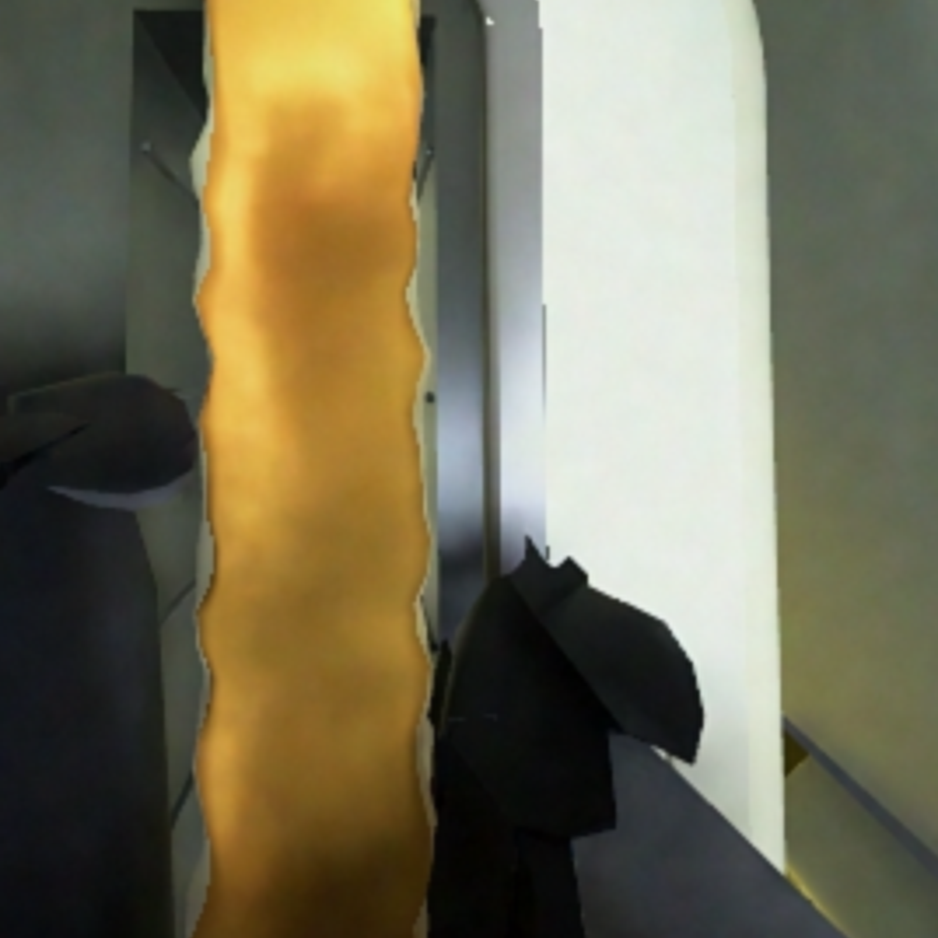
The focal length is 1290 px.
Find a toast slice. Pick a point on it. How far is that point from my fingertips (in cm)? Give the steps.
Where the fingertips would meet: pixel (324, 665), depth ≈ 10.2 cm
Toast slice: pixel (316, 607), depth ≈ 7.9 cm
Ahead = object depth − fingertip depth = 7.9 − 10.2 = -2.3 cm
Right of the fingertips ≈ 0.1 cm
Down from the fingertips ≈ -0.9 cm
Distance = √(ahead² + right² + down²) = √((-2.3)² + 0.1² + (-0.9)²) = 2.5 cm
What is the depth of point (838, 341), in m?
0.160
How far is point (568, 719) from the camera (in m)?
0.080
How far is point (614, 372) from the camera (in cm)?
11.1
